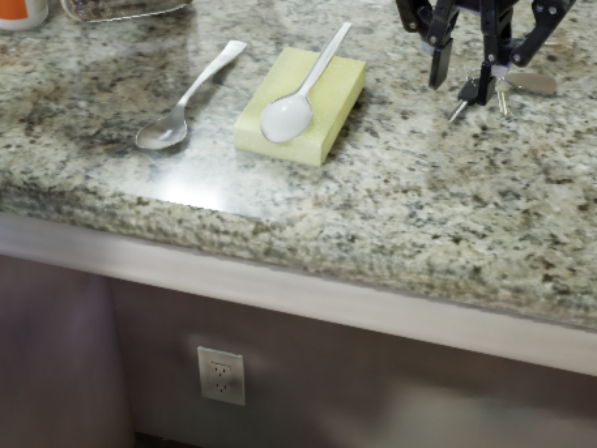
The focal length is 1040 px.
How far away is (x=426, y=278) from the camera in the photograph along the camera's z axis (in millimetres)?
683

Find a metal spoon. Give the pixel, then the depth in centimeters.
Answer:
(156, 139), 76.4 centimeters

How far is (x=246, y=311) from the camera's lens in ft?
4.78

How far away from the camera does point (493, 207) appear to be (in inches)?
28.24

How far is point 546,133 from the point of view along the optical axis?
0.78m

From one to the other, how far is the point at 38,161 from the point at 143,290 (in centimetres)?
75.0

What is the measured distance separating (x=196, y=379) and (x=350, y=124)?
887 millimetres

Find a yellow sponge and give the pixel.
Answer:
[338,89]

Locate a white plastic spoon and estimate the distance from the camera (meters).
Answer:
[278, 127], 0.739 meters

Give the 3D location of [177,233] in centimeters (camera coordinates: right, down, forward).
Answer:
(-8.4, 0.6, 71.7)

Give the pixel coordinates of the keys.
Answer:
[525, 80]

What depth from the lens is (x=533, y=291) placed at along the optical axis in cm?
66.8

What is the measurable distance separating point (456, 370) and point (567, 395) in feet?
0.49

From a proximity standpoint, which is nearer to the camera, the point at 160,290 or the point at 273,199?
the point at 273,199

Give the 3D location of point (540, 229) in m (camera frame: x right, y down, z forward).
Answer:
(0.163, 0.004, 0.701)

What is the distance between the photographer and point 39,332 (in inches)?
50.50

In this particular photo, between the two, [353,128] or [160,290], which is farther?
[160,290]

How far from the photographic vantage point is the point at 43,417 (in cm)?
134.2

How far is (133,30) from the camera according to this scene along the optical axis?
0.88 m

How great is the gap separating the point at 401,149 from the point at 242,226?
0.461ft
